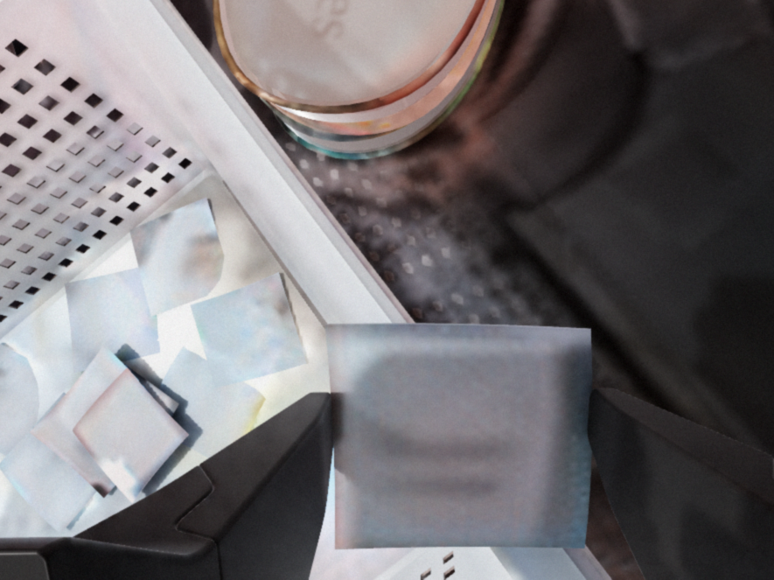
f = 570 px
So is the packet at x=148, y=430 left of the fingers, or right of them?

left

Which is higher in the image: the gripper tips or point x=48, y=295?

point x=48, y=295

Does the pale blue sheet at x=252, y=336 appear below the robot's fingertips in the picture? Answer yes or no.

no

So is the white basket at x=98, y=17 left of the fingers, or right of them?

left

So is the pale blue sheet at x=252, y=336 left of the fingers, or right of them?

left

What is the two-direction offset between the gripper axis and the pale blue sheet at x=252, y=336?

left by 8.6 cm; down by 5.2 cm

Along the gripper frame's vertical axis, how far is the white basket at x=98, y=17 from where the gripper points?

up by 9.3 cm

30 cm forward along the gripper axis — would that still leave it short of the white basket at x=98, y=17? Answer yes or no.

no

